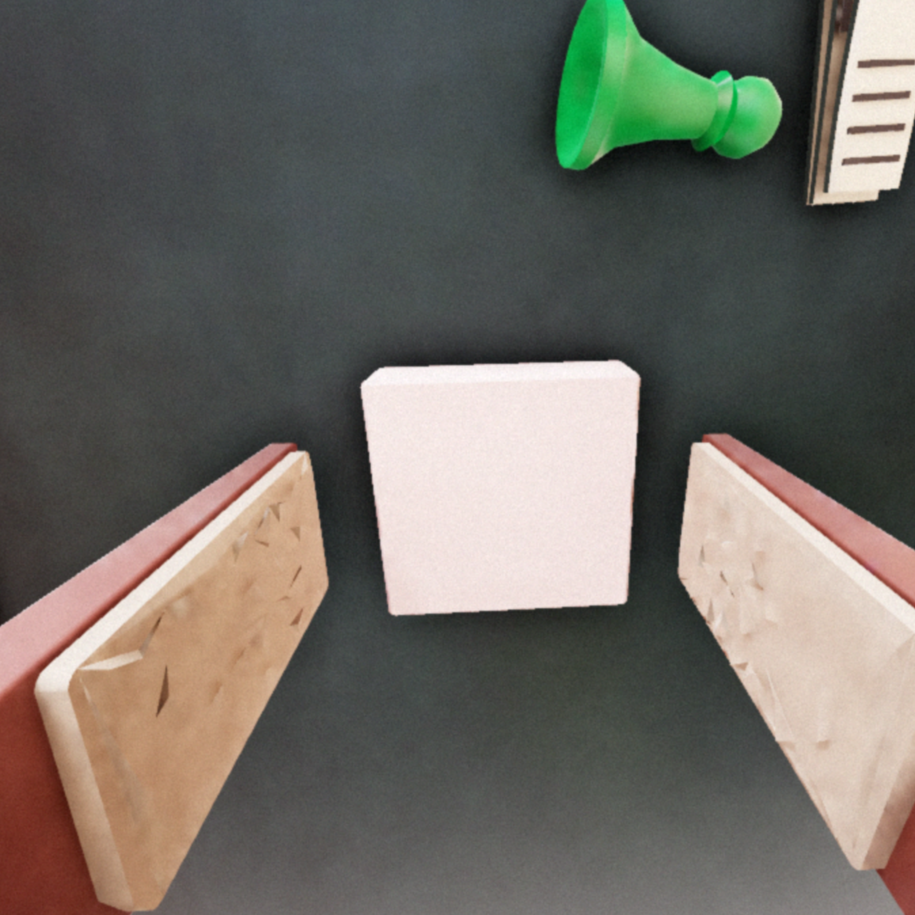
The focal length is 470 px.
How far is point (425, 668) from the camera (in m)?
0.092
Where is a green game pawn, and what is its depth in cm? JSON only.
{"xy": [626, 90], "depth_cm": 5.0}
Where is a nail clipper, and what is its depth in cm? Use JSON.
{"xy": [889, 38], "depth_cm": 5.7}
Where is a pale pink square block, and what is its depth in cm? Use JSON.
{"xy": [467, 524], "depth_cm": 7.0}
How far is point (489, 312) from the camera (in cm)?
7.2
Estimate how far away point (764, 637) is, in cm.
4.9
